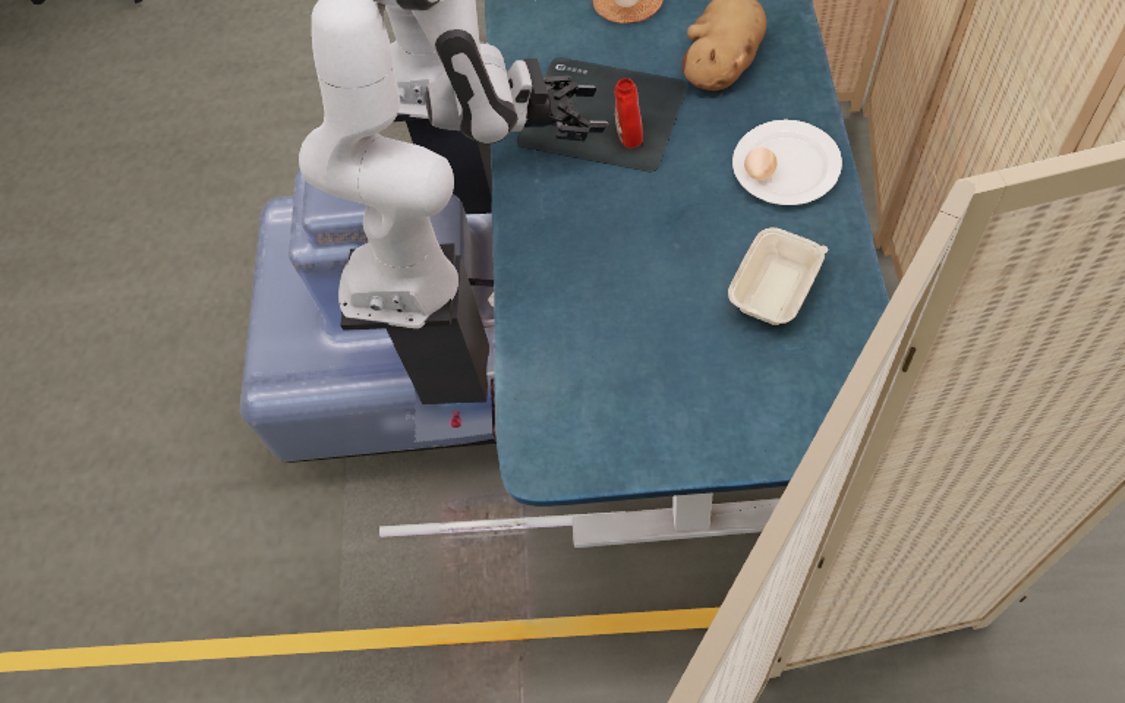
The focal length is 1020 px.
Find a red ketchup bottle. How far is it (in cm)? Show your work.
Location: (633, 128)
Opposite edges: (622, 79), (632, 147)
Apparent span = √((632 − 622)² + (147 − 79)²) = 69 px
Real span ≈ 14.0 cm
Depth = focal length × real span ÷ apparent span = 1020 × 14.0 ÷ 69 = 207.0 cm
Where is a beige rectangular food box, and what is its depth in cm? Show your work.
Location: (772, 264)
Opposite edges: (754, 317), (796, 234)
Apparent span = √((796 − 754)² + (317 − 234)²) = 93 px
Real span ≈ 17.3 cm
Depth = focal length × real span ÷ apparent span = 1020 × 17.3 ÷ 93 = 189.7 cm
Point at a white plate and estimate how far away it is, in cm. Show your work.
Location: (793, 148)
Opposite edges: (732, 162), (842, 162)
Apparent span = 842 − 732 = 110 px
Real span ≈ 20.7 cm
Depth = focal length × real span ÷ apparent span = 1020 × 20.7 ÷ 110 = 191.9 cm
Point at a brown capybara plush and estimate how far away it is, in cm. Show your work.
Location: (724, 49)
Opposite edges: (697, 18), (749, 64)
Apparent span = √((749 − 697)² + (64 − 18)²) = 69 px
Real span ≈ 14.8 cm
Depth = focal length × real span ÷ apparent span = 1020 × 14.8 ÷ 69 = 218.8 cm
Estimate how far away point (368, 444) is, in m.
2.370
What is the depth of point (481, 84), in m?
1.644
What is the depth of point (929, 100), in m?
2.234
